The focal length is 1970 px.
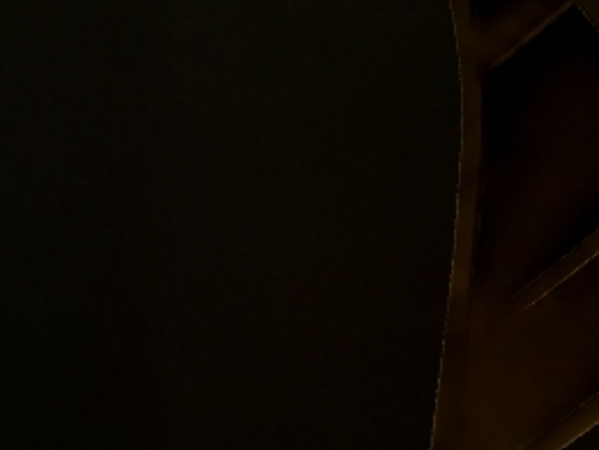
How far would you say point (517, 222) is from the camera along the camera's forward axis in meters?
0.34

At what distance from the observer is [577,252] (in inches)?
12.83

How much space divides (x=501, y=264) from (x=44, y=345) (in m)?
0.60

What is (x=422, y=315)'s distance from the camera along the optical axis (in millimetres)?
913

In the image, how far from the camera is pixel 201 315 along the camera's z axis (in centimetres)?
90.9

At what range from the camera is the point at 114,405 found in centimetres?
91.0

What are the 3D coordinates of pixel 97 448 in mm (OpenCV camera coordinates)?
(-93, 103, 910)

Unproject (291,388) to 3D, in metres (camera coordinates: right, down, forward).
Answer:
(-0.004, 0.076, 0.914)

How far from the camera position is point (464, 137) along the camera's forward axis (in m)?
0.33

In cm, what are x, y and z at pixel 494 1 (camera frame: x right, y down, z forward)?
(3.1, -3.6, 32.0)

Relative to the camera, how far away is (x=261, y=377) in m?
0.91

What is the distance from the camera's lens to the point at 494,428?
34.3cm

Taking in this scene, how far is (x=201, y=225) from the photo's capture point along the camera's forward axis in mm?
907
